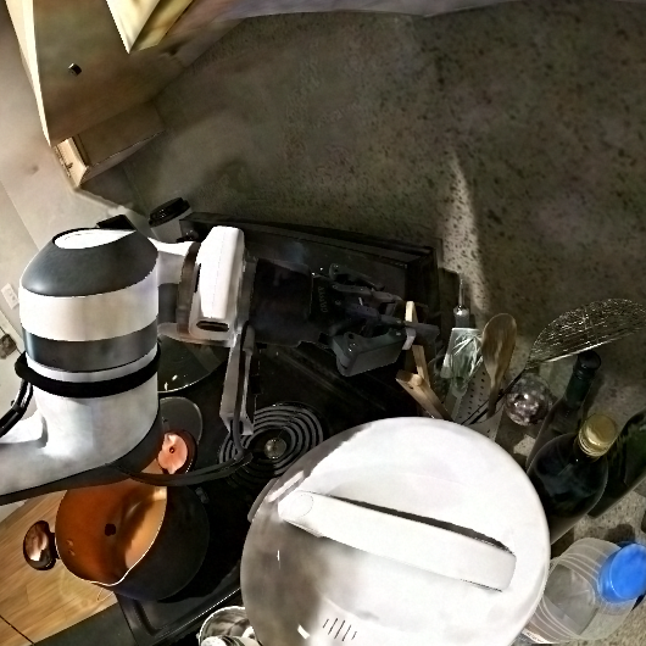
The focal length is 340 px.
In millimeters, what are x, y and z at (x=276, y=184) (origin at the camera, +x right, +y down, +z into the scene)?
(-86, -266, 610)

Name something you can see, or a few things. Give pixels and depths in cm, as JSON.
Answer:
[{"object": "white rice cooker", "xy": [373, 544], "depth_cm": 19.5}, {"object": "shiny rounded utensil", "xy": [529, 391], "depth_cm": 32.9}, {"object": "wooden spoon", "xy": [500, 347], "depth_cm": 32.5}, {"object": "wooden utensil handle", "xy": [428, 401], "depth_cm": 32.4}]

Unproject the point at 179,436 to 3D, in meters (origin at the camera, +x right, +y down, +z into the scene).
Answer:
(-0.189, 0.152, 0.406)

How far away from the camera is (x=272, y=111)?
0.48 m

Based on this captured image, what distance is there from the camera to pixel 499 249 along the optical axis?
362mm

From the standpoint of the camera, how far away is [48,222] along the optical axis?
3.922 feet

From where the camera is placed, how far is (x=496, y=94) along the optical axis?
24.9 centimetres

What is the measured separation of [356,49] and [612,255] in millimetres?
360

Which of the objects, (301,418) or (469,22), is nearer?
(469,22)

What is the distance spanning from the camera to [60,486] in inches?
6.30

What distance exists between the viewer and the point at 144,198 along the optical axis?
1.38 meters

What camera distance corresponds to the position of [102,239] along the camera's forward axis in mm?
173

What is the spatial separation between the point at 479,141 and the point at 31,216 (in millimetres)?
1769

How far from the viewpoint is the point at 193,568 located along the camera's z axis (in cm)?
36.2

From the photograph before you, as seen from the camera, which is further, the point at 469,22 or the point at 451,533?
the point at 469,22

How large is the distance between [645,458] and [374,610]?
1.055 ft

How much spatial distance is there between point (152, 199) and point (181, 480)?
1420mm

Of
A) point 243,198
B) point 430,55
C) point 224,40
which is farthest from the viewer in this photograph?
point 243,198
